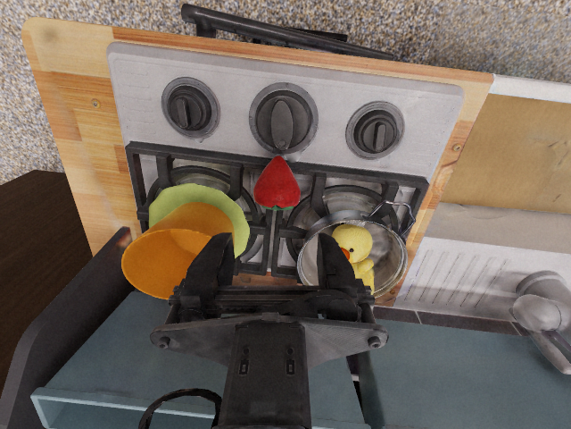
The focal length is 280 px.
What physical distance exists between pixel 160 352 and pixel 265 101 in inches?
9.15

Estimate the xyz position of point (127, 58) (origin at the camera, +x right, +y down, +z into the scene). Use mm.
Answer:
(-124, -122, 218)

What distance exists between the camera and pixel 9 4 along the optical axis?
65.6 centimetres

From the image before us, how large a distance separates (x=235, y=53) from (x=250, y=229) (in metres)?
0.15

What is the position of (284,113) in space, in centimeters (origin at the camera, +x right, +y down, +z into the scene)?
(-0.1, -7.8, 21.3)

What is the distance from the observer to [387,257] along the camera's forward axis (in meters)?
0.28

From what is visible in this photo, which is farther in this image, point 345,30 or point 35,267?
point 345,30

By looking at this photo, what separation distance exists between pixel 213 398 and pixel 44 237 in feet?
2.40

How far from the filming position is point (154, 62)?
0.716ft

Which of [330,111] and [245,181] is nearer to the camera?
[330,111]

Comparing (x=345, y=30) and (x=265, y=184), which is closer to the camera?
(x=265, y=184)

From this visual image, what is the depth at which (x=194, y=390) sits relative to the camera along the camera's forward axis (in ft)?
0.31

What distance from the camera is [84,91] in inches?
9.62

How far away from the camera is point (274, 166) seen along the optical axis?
0.23 m

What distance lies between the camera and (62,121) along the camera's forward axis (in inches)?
10.20

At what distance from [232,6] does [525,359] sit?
0.81 m

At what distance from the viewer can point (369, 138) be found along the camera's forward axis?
8.94 inches

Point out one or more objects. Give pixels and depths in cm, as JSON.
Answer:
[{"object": "tap", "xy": [539, 315], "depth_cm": 28.3}, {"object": "red strawberry", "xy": [284, 184], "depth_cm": 22.3}, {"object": "stove knob", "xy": [383, 124], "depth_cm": 21.4}]
